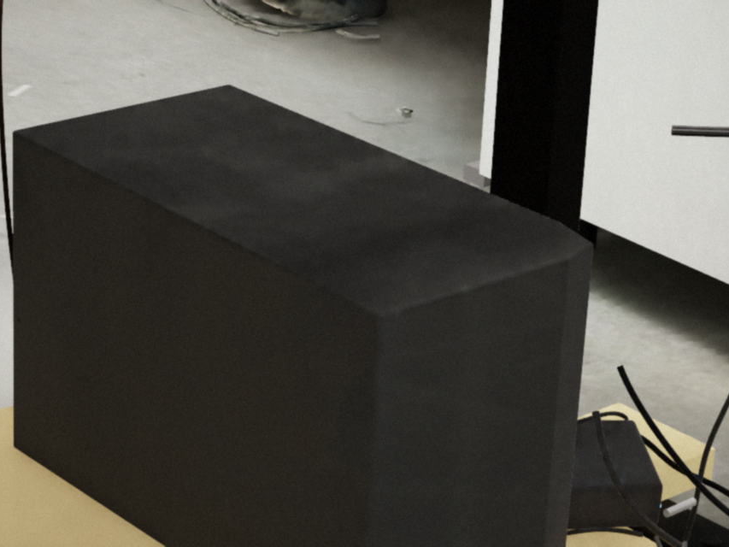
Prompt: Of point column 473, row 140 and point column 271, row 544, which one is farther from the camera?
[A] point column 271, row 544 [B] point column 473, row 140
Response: B

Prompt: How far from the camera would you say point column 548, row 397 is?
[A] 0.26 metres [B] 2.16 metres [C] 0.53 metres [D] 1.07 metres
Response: B

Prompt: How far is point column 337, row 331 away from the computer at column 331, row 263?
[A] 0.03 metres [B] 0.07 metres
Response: B

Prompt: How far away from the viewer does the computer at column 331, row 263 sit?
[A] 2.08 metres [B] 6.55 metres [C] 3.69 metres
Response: A

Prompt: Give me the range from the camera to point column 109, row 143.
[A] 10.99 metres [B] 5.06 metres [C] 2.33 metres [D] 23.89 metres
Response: C

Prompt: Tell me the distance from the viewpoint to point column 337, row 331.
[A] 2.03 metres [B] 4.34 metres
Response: A

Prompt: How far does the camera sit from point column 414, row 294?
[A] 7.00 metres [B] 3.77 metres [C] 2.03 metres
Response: C

